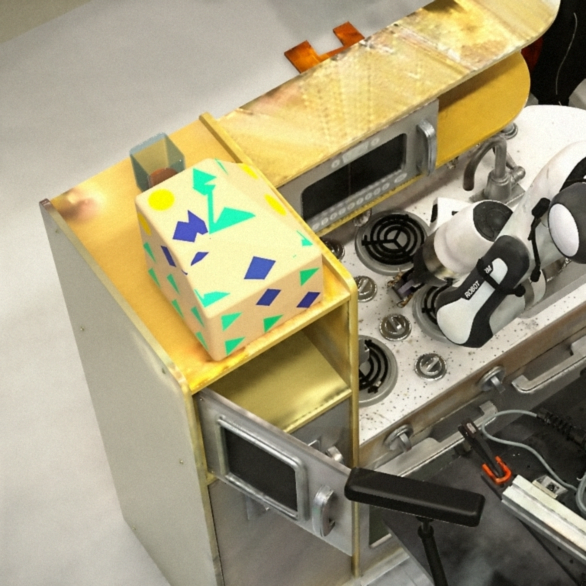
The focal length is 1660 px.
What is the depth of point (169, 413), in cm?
231.4
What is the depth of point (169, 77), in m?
3.82
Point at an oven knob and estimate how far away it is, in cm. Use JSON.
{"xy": [405, 436], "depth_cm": 266.7}
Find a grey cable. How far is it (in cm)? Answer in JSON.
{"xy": [581, 494], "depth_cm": 237.4}
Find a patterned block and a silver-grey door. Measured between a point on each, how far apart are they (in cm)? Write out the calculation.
Patterned block: pixel (239, 225), depth ≈ 212.0 cm
Silver-grey door: pixel (245, 443), depth ≈ 223.7 cm
Difference across the image ≈ 29.0 cm
Depth difference = 223.7 − 212.0 = 11.7 cm
Straight-line distance = √(difference across the image² + depth difference²) = √(29.0² + 11.7²) = 31.3 cm
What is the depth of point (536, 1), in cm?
257.0
